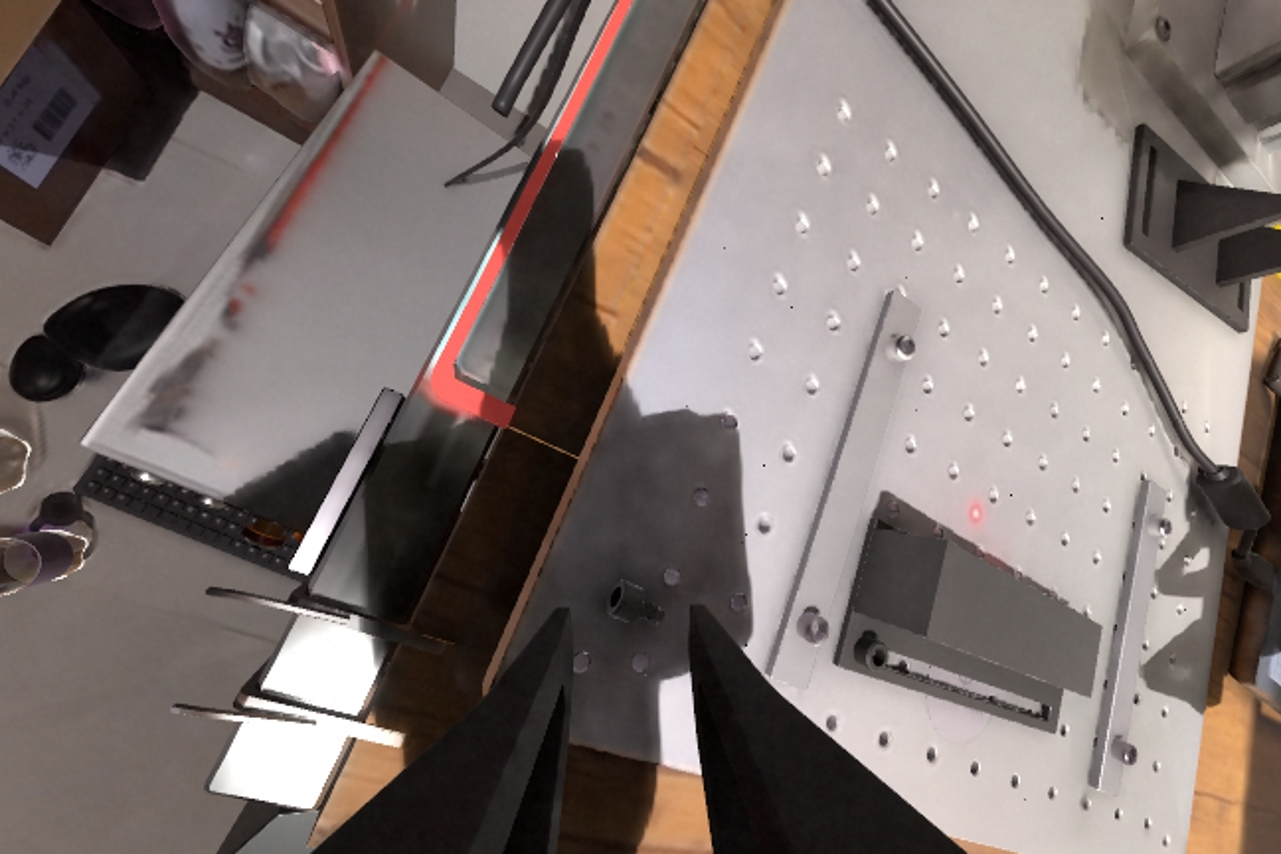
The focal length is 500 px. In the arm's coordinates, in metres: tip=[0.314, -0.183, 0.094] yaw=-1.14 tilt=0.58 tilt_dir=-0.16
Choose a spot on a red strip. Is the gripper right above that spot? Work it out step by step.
Red strip: pixel (439, 384)
Going straight down, the gripper lands at: (591, 592)
Error right in the image: about -0.039 m
Error up in the image: about 0.057 m
Image right, in the arm's axes = (cos(yaw), sin(yaw)) = (cos(-1.14), sin(-1.14)) = (0.418, -0.909)
Image up, in the arm's axes = (-sin(yaw), cos(yaw)) = (0.909, 0.418)
Move = error right * image right + error up * image up = -0.039 * (0.418, -0.909) + 0.057 * (0.909, 0.418) = (0.036, 0.059) m
New position = tip + move = (0.314, -0.183) + (0.036, 0.059) = (0.350, -0.124) m
Distance to move = sqrt(0.036^2 + 0.059^2) = 0.069 m
Lined up (within 0.02 m)? 0.069 >= 0.02, so no
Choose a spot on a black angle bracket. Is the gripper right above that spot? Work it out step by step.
Black angle bracket: pixel (932, 592)
Going straight down, the gripper lands at: (591, 592)
Error right in the image: about 0.096 m
Error up in the image: about -0.004 m
Image right, in the arm's axes = (cos(yaw), sin(yaw)) = (cos(-1.14), sin(-1.14)) = (0.418, -0.909)
Image up, in the arm's axes = (-sin(yaw), cos(yaw)) = (0.909, 0.418)
Move = error right * image right + error up * image up = 0.096 * (0.418, -0.909) + (-0.004) * (0.909, 0.418) = (0.036, -0.089) m
New position = tip + move = (0.314, -0.183) + (0.036, -0.089) = (0.350, -0.272) m
Distance to move = sqrt(0.036^2 + (-0.089)^2) = 0.096 m
Lined up (within 0.02 m)? 0.096 >= 0.02, so no
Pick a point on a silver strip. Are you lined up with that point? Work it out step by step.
Silver strip: pixel (847, 507)
Going straight down, the gripper lands at: (591, 592)
Error right in the image: about 0.089 m
Error up in the image: about 0.019 m
Image right, in the arm's axes = (cos(yaw), sin(yaw)) = (cos(-1.14), sin(-1.14)) = (0.418, -0.909)
Image up, in the arm's axes = (-sin(yaw), cos(yaw)) = (0.909, 0.418)
Move = error right * image right + error up * image up = 0.089 * (0.418, -0.909) + 0.019 * (0.909, 0.418) = (0.054, -0.073) m
New position = tip + move = (0.314, -0.183) + (0.054, -0.073) = (0.368, -0.256) m
Distance to move = sqrt(0.054^2 + (-0.073)^2) = 0.091 m
Lined up (within 0.02 m)? 0.091 >= 0.02, so no
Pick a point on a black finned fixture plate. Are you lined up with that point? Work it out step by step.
Black finned fixture plate: pixel (1177, 200)
Going straight down, the gripper lands at: (591, 592)
Error right in the image: about 0.322 m
Error up in the image: about 0.167 m
Image right, in the arm's axes = (cos(yaw), sin(yaw)) = (cos(-1.14), sin(-1.14)) = (0.418, -0.909)
Image up, in the arm's axes = (-sin(yaw), cos(yaw)) = (0.909, 0.418)
Move = error right * image right + error up * image up = 0.322 * (0.418, -0.909) + 0.167 * (0.909, 0.418) = (0.286, -0.223) m
New position = tip + move = (0.314, -0.183) + (0.286, -0.223) = (0.600, -0.406) m
Distance to move = sqrt(0.286^2 + (-0.223)^2) = 0.363 m
Lined up (within 0.02 m)? 0.363 >= 0.02, so no
